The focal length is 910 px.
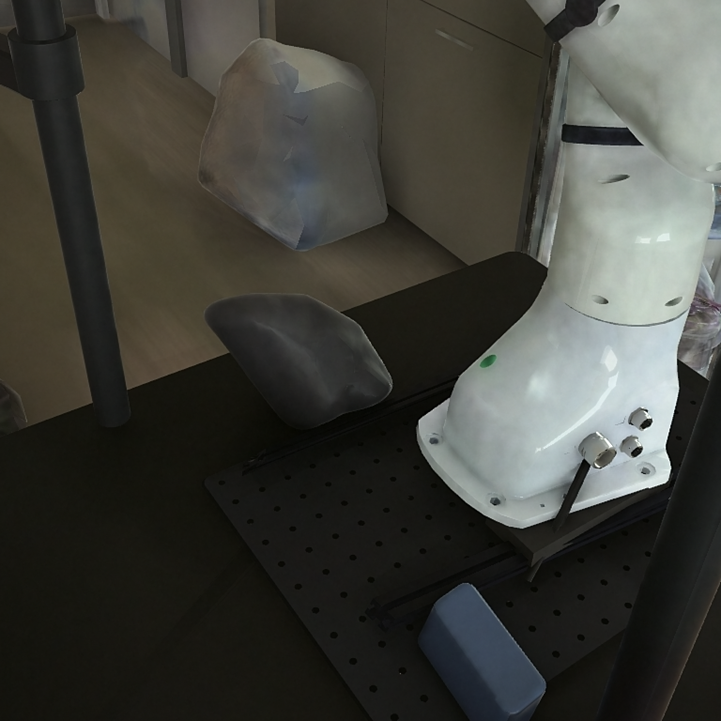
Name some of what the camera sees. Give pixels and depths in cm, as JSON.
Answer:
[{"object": "blue rectangular block", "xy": [460, 657], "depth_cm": 61.4}]

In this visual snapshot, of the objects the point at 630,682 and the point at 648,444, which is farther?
the point at 648,444

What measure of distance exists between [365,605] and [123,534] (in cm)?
21.1

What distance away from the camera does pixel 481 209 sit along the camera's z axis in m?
2.201

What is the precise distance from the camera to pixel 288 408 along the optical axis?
79.8 centimetres

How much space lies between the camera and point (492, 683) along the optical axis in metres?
0.592

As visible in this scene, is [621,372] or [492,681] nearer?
[492,681]

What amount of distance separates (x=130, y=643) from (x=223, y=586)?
0.268 feet

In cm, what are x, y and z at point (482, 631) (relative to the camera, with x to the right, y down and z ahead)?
(8.3, 18.5, 62.2)

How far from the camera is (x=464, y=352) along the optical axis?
37.29 inches

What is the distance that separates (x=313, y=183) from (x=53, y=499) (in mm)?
1713

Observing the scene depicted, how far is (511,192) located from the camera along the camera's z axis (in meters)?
2.084

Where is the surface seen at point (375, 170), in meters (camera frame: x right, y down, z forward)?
(0.042, -0.514, 2.471)

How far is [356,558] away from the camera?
0.721 m

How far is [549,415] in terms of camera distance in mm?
692

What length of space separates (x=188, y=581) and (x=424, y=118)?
1774 mm

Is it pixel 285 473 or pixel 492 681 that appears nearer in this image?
pixel 492 681

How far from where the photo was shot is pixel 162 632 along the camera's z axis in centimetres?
67.7
